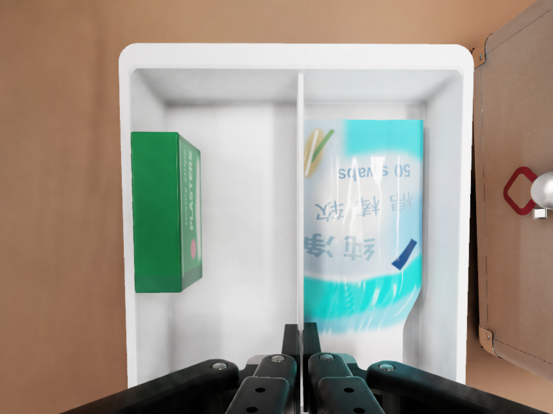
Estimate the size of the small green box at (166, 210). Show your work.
Physical size: about 6.4 cm
Endpoints: (165, 132), (168, 292)
Size in the image = sqrt((168 - 165)^2 + (292 - 132)^2) = 160 px
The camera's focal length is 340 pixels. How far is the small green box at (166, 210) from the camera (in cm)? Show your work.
Depth = focal length * physical size / size in the image = 340 * 6.4 / 160 = 13.6 cm
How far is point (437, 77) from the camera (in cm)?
14.5
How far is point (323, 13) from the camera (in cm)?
25.4
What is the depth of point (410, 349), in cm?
17.8
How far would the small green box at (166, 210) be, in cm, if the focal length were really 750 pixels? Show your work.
Depth = focal length * physical size / size in the image = 750 * 6.4 / 160 = 30.0 cm
